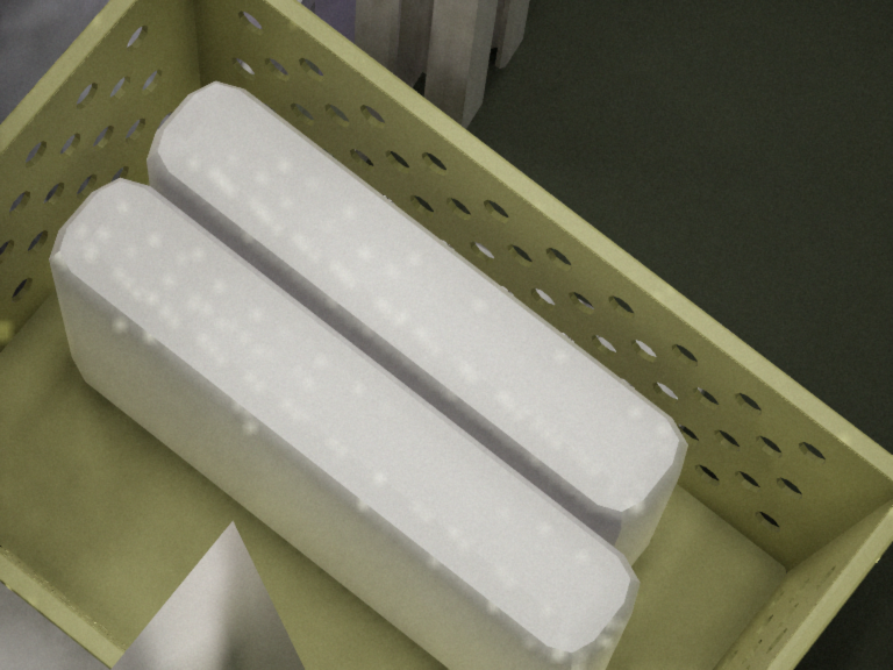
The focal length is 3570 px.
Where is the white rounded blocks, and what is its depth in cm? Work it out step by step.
Pixel: (290, 305)
Edge pixels: (99, 188), (635, 601)
Apparent size = sqrt((635 - 99)^2 + (601 - 188)^2) = 677 px
Physical size ≈ 17.9 cm
Distance from the camera = focal length * physical size / apparent size = 3570 * 17.9 / 677 = 94.4 cm
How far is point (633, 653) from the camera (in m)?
1.04
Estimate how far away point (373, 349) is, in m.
0.96
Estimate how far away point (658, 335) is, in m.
0.98
